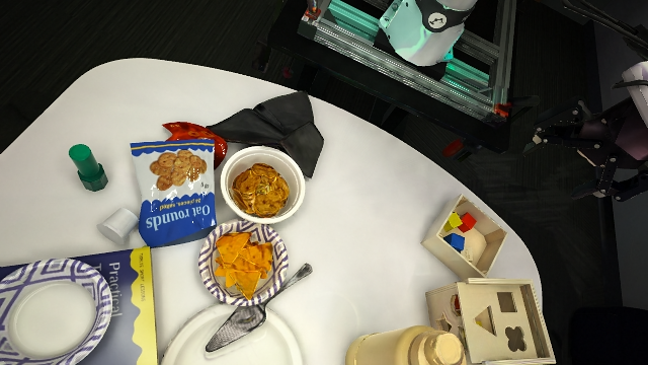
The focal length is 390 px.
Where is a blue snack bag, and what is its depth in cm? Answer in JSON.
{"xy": [166, 176], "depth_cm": 66.5}
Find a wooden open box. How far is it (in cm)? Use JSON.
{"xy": [495, 235], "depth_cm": 85.1}
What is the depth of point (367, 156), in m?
0.88
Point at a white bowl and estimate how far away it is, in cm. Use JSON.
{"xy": [292, 173], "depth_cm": 75.3}
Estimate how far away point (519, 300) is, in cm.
68.9
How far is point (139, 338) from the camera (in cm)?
56.5
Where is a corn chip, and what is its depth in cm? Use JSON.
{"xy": [228, 253], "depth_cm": 67.2}
